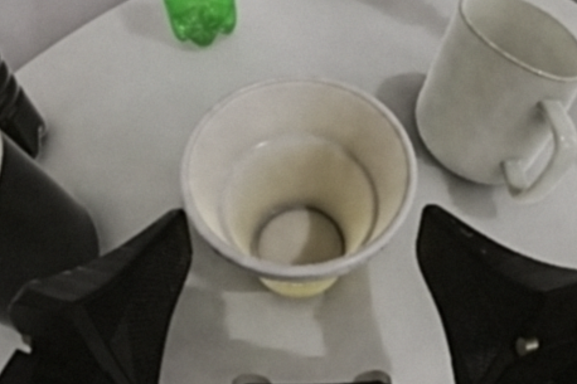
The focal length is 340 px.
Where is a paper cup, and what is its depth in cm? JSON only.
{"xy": [282, 186], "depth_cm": 16.6}
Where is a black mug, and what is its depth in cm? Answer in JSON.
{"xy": [30, 223], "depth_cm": 11.1}
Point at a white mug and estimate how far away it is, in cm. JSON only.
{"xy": [498, 132], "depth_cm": 15.8}
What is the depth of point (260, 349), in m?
0.142
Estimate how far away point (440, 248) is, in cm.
10.1
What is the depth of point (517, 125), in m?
0.150
